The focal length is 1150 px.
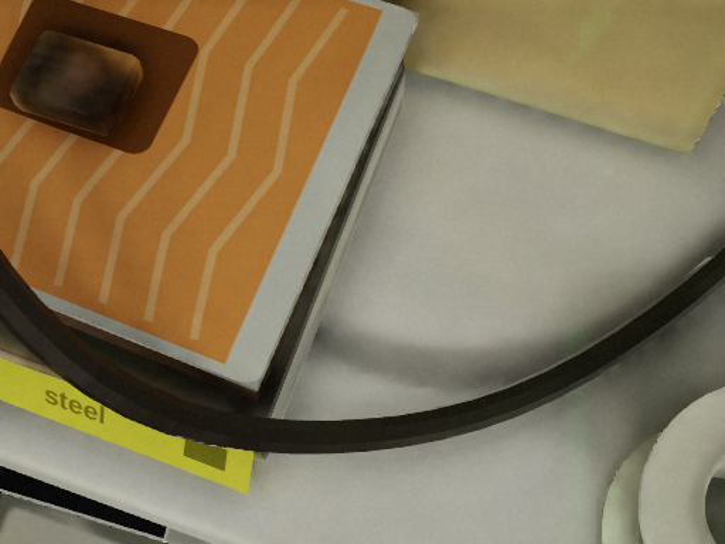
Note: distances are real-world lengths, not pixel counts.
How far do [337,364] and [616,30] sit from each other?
3.35 inches

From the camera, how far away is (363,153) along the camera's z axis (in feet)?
0.74

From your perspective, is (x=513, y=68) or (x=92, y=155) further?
(x=513, y=68)

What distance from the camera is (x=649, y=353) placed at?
0.23 meters

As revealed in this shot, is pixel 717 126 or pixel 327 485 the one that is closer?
pixel 327 485

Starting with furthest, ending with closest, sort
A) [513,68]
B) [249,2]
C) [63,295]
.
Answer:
[513,68] > [249,2] > [63,295]

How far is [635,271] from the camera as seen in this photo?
0.24 m

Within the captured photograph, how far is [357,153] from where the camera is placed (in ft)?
0.68

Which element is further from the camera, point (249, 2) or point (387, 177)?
point (387, 177)

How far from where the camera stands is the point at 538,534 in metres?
0.22

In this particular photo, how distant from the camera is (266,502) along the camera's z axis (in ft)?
0.73

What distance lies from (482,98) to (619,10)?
0.05 m

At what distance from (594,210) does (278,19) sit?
0.08 meters

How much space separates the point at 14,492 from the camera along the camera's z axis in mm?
363

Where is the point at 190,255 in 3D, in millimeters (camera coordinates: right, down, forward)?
(-30, -3, 201)

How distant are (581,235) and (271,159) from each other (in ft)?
0.24

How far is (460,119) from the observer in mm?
254

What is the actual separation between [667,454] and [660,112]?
0.08m

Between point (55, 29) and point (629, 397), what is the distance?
13.3 cm

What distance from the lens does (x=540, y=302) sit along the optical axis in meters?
0.24

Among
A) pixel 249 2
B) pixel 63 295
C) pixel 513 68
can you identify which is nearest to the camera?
pixel 63 295

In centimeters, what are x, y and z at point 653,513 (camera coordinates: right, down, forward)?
(4.8, 4.0, 18.8)

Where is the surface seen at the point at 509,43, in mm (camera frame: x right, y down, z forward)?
(30, -47, 234)
